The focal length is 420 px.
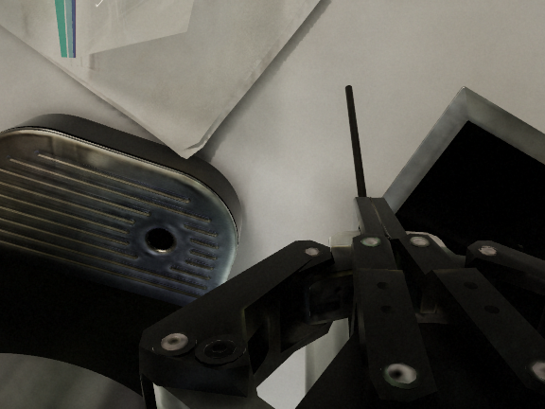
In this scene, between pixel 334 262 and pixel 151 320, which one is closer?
pixel 334 262

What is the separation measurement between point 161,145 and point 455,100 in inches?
8.68

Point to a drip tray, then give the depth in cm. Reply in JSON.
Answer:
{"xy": [125, 145], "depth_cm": 30.6}

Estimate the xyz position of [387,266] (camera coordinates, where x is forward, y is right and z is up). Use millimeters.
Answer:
(111, 31, -17)

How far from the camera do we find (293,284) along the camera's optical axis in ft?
0.362

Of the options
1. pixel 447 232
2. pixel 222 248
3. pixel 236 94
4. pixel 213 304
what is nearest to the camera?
pixel 213 304

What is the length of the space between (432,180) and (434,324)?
604mm

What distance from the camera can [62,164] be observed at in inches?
11.77

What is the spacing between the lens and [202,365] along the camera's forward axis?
0.080 meters

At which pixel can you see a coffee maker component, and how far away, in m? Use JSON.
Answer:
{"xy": [180, 249], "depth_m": 0.328}

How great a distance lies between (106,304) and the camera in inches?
13.16

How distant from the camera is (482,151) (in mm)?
626

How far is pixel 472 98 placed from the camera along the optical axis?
0.297m

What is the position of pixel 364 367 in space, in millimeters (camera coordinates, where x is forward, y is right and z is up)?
(76, 17, -30)

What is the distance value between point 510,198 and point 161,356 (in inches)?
27.88

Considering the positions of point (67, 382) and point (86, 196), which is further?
point (86, 196)

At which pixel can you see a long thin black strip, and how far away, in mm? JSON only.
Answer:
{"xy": [356, 156], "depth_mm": 188}

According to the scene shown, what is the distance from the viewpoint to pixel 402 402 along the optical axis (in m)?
0.066

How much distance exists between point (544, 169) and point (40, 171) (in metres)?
0.673

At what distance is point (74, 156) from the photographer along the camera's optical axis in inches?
11.64
